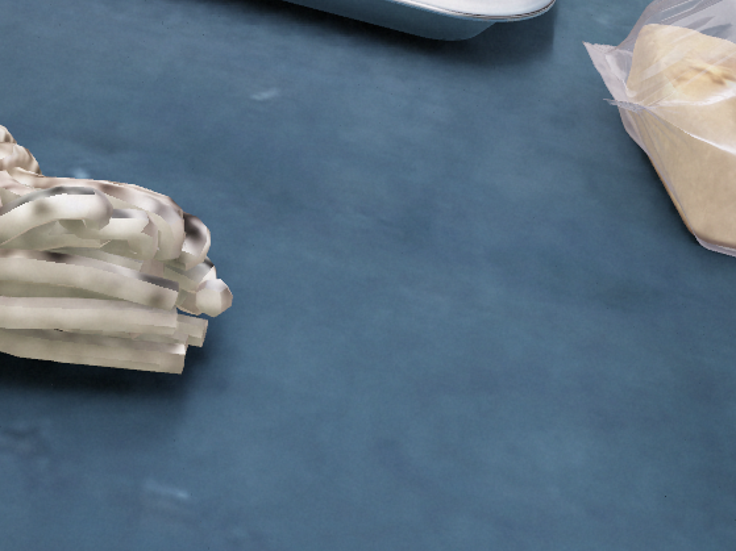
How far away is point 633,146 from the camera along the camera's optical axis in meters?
0.350

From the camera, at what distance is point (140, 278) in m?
0.212

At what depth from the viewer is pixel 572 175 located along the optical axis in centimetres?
33.0

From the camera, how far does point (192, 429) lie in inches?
8.94

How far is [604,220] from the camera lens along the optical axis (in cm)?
31.5

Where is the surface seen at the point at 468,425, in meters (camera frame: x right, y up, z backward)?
(0.019, -0.028, -0.243)

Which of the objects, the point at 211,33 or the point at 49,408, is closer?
the point at 49,408

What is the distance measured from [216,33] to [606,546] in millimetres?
191

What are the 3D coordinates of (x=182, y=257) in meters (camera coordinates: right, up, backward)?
(-0.032, 0.003, -0.227)

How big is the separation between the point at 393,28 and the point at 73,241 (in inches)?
7.46

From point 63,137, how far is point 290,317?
7.7cm

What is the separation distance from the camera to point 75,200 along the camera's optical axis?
20.3 centimetres

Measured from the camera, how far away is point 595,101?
0.368 metres

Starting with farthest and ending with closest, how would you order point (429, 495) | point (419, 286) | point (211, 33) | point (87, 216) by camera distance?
point (211, 33)
point (419, 286)
point (429, 495)
point (87, 216)

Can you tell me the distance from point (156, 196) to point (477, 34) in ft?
0.614

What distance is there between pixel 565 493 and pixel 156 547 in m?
0.074

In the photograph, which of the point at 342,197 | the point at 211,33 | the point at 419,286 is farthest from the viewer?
the point at 211,33

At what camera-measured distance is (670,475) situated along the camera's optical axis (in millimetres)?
243

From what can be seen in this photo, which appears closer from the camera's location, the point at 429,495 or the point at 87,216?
the point at 87,216

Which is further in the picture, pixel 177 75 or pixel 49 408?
pixel 177 75

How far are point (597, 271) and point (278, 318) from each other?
8.0 centimetres

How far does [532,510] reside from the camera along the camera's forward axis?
0.228 metres

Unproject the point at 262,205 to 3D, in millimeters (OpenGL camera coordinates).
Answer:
(-23, 16, -289)
